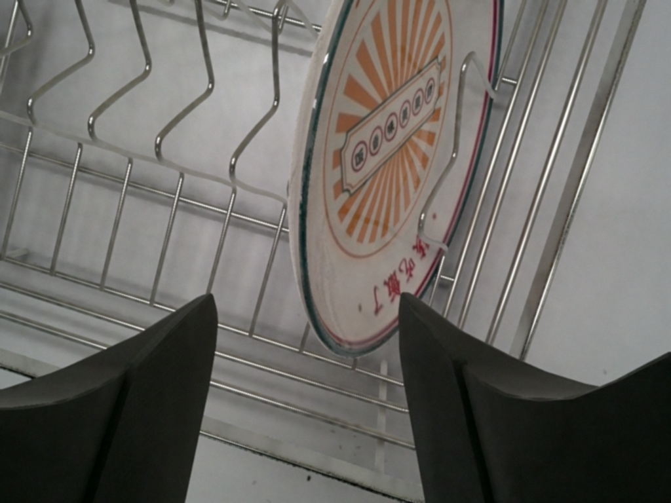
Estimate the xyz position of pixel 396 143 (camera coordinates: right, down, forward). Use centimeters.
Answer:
(2.5, -4.4, 20.8)

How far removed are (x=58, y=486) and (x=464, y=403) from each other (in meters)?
0.062

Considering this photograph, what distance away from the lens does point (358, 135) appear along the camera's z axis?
0.586 feet

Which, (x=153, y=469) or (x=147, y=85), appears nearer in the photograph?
(x=153, y=469)

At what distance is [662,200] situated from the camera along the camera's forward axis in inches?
11.36

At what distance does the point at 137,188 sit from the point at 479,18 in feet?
0.646

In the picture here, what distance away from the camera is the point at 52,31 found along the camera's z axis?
31.0cm

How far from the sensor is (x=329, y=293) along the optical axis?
186mm

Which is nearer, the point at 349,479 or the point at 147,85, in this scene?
the point at 349,479

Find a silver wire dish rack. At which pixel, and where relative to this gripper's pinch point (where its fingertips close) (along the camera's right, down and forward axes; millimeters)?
(316, 466), offset (3, 75, 51)

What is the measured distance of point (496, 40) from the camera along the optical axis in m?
0.247

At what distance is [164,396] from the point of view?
103 mm

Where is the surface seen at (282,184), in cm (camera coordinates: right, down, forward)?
(-3.2, -4.0, 30.4)

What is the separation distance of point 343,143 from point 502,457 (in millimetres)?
122

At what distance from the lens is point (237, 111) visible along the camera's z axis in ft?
0.996

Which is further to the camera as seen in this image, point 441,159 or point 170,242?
point 170,242

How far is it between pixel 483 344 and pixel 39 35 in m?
0.335

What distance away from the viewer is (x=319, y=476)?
31.2 cm
